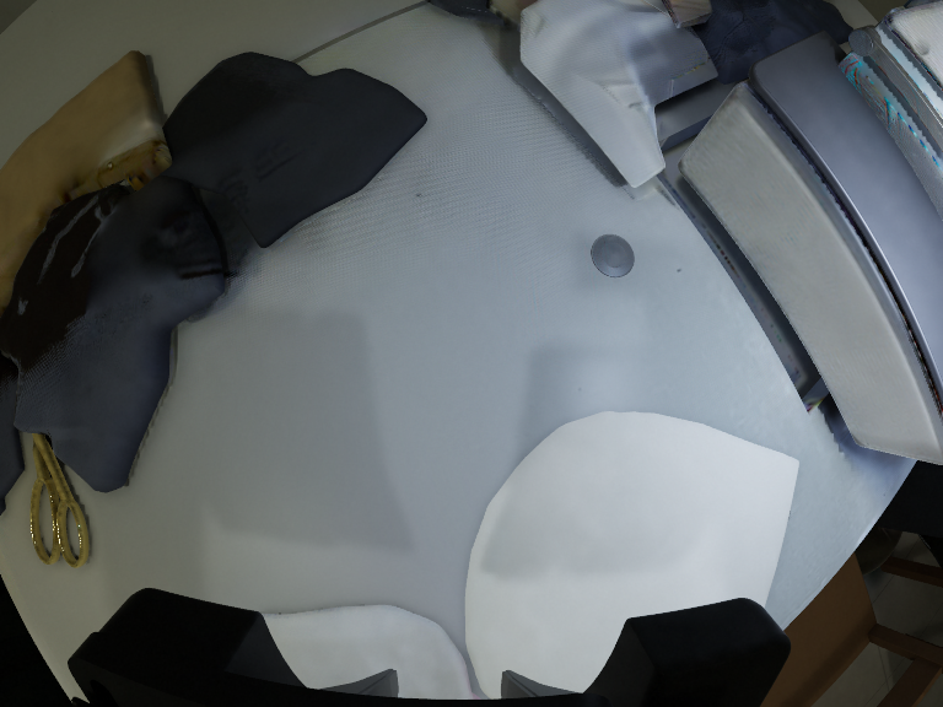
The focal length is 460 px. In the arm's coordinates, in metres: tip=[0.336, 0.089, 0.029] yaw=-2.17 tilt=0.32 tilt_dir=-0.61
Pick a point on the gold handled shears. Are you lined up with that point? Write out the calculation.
Gold handled shears: pixel (60, 535)
Going straight down, the gripper lands at: (450, 596)
Error right in the picture ~ -0.255 m
Error up in the picture ~ 0.000 m
Picture right, in the arm's axes = (cos(yaw), sin(yaw)) = (cos(-2.17), sin(-2.17)) = (-0.564, -0.826)
Picture up, in the arm's axes = (-sin(yaw), cos(yaw)) = (0.826, -0.564)
Move = error right * picture right + error up * picture up = -0.255 * (-0.564, -0.826) + 0.000 * (0.826, -0.564) = (0.144, 0.211) m
Target = tip + move = (0.336, 0.089) + (0.144, 0.211) = (0.480, 0.300) m
Distance to move = sqrt(0.144**2 + 0.211**2) = 0.255 m
Lined up (within 0.02 m)? 0.255 >= 0.02, so no
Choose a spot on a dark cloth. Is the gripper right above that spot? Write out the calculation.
Dark cloth: pixel (112, 275)
Going straight down, the gripper lands at: (450, 596)
Error right in the picture ~ -0.204 m
Error up in the picture ~ 0.166 m
Picture right, in the arm's axes = (cos(yaw), sin(yaw)) = (cos(-2.17), sin(-2.17)) = (-0.564, -0.826)
Picture up, in the arm's axes = (-sin(yaw), cos(yaw)) = (0.826, -0.564)
Move = error right * picture right + error up * picture up = -0.204 * (-0.564, -0.826) + 0.166 * (0.826, -0.564) = (0.252, 0.075) m
Target = tip + move = (0.336, 0.089) + (0.252, 0.075) = (0.588, 0.164) m
Distance to move = sqrt(0.252**2 + 0.075**2) = 0.263 m
Lined up (within 0.02 m)? 0.263 >= 0.02, so no
